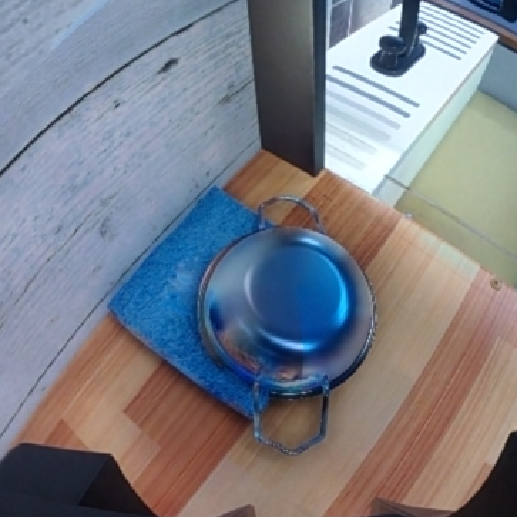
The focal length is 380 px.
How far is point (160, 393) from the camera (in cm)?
19.1
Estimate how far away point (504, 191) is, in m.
0.367
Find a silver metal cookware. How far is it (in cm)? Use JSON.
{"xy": [291, 311], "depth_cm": 17.3}
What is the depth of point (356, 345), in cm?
18.4
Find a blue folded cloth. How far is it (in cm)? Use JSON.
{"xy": [181, 264], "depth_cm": 21.0}
